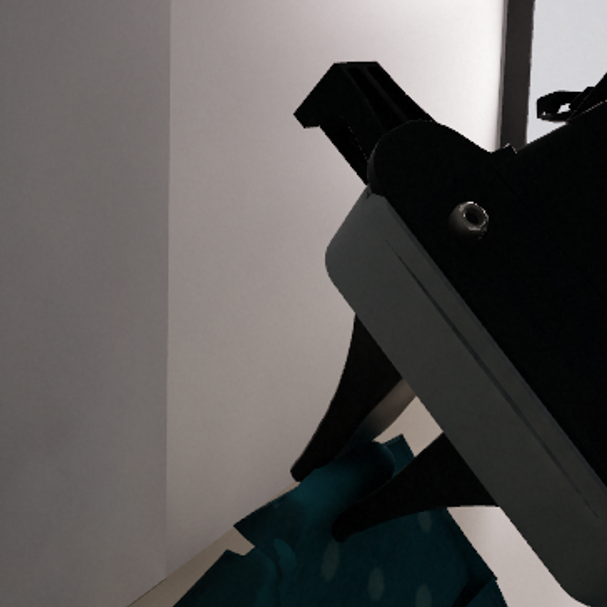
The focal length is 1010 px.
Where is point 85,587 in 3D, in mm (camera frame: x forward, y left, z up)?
(977, 210, -274)

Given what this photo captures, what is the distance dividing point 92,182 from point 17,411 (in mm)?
219

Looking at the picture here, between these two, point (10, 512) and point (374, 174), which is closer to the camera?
point (374, 174)

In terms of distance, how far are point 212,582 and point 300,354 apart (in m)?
1.146

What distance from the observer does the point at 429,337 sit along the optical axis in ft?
0.534

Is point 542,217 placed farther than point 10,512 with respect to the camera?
No

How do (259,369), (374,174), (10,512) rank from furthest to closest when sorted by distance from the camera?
(259,369), (10,512), (374,174)

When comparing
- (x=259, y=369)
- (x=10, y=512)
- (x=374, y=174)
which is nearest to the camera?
(x=374, y=174)

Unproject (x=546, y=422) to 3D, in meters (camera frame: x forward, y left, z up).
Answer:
(0.151, -0.036, -0.017)

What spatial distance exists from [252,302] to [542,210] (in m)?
1.105

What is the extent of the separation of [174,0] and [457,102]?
1166 millimetres

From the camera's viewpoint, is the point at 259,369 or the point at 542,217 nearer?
the point at 542,217

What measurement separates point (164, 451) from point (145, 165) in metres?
0.310

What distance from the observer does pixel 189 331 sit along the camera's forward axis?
3.679 feet

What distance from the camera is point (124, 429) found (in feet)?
3.326

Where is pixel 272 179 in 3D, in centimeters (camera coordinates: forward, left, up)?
(128.8, 4.0, 15.9)

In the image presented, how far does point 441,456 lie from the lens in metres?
0.245

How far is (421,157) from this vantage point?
6.51 inches

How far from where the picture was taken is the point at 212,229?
45.28 inches

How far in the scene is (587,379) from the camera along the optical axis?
0.506 feet

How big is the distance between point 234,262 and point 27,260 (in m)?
0.396

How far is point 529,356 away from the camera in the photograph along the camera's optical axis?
153 mm

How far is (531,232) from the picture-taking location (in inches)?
6.49
